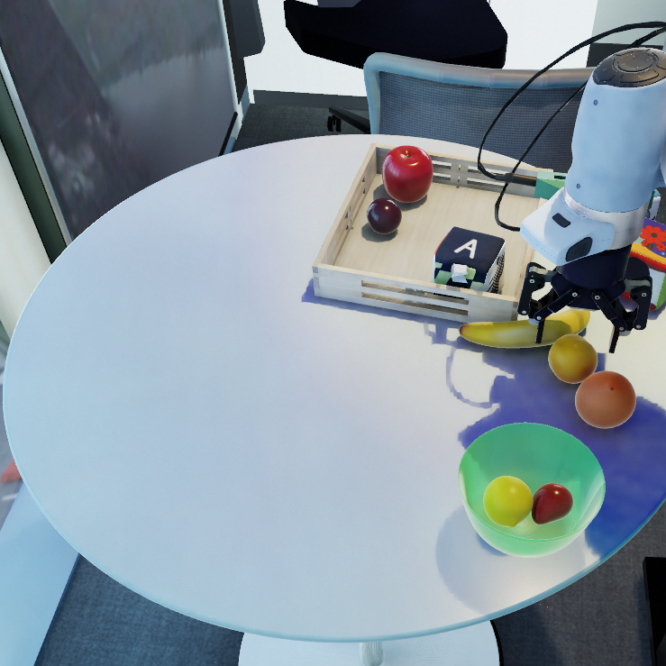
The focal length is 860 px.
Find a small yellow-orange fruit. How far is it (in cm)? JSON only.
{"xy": [576, 354], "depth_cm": 104.9}
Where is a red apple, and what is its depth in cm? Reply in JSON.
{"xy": [417, 169], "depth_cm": 125.2}
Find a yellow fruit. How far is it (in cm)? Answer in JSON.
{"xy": [505, 500], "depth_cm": 91.2}
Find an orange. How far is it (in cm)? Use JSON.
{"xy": [606, 404], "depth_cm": 99.0}
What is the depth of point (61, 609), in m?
2.08
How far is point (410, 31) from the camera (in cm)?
245.3
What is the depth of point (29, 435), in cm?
103.9
